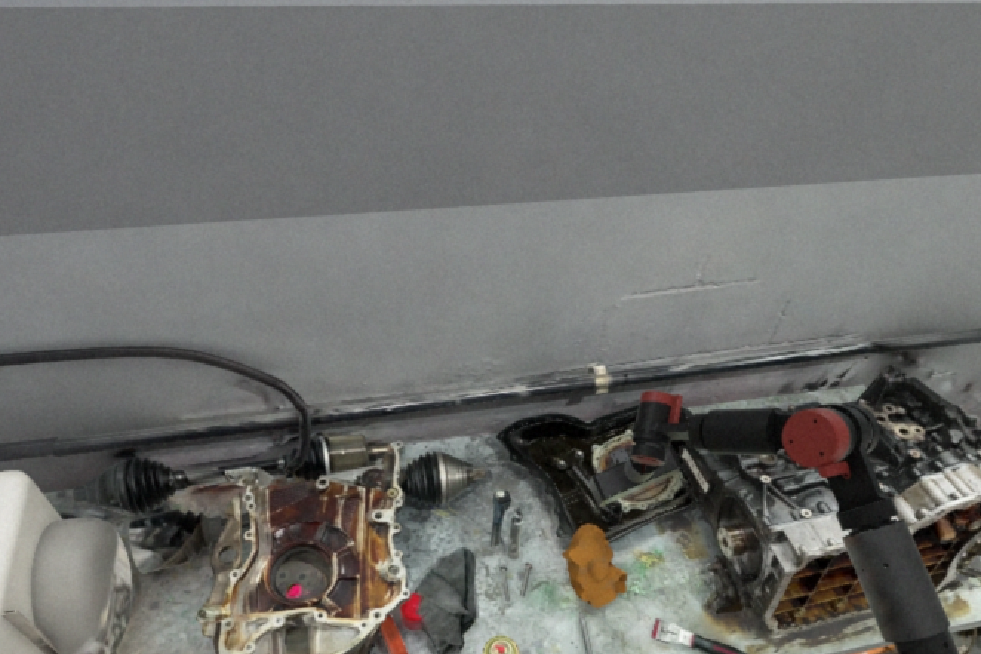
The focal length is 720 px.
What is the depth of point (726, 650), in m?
1.257
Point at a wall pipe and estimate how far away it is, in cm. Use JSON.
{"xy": [670, 371], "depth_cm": 147.2}
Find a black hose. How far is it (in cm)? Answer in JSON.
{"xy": [196, 355], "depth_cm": 118.9}
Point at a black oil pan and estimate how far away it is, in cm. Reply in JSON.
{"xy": [532, 435], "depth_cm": 152.1}
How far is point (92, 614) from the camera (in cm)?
105.1
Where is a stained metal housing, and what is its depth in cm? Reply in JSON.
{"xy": [360, 552], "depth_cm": 119.2}
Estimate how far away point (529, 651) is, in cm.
124.8
